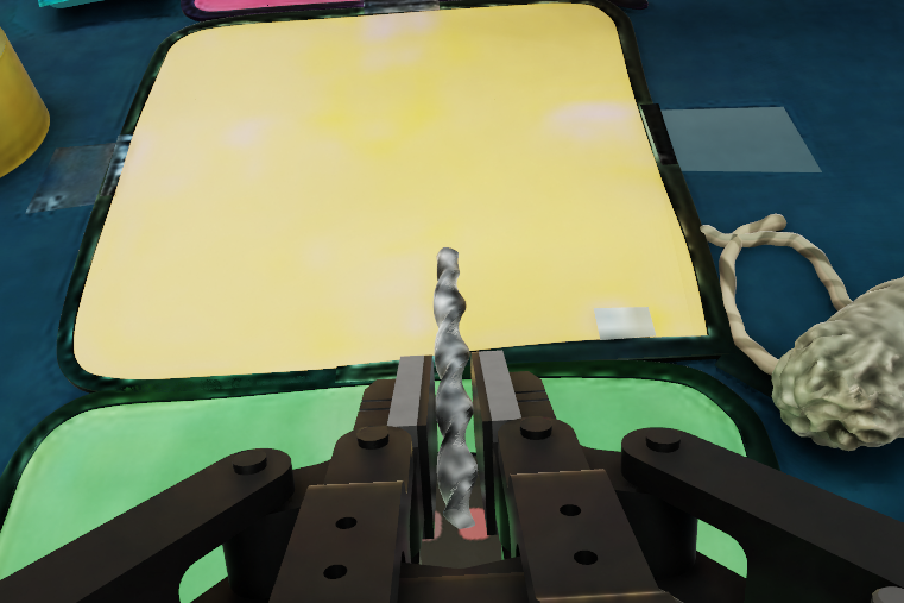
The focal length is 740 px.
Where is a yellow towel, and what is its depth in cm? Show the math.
Location: (548, 227)
Edges: (35, 191), (691, 196)
Size in the image = √((691 − 35)² + (196 − 191)²) = 656 px
Physical size ≈ 34.1 cm
Distance from the camera = focal length × physical size / size in the image = 740 × 34.1 / 656 = 38.5 cm
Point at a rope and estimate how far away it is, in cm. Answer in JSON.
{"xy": [879, 374], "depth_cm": 25.0}
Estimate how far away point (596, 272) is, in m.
0.337
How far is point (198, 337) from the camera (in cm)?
32.6
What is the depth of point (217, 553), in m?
0.264
